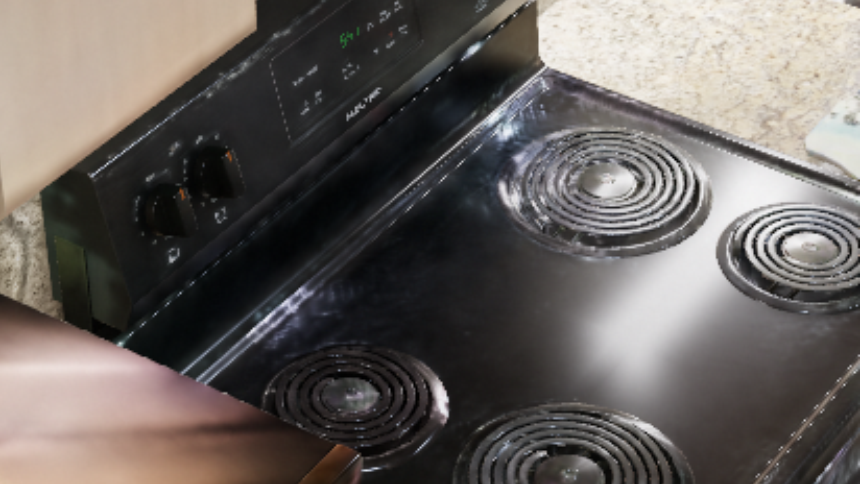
| the stove knob near (216, 178) width estimate | 0.04 m. |
| the stove knob near (216, 178) depth from viewpoint | 2.19 m. |
| the stove coil near (353, 401) z-depth | 2.26 m. |
